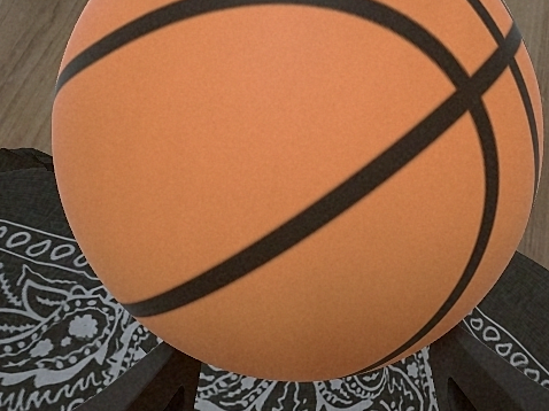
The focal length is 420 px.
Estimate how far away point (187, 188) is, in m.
0.06
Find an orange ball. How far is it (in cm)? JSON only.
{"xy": [314, 91], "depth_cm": 5.8}
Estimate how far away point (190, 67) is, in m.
0.06
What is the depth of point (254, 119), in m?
0.06
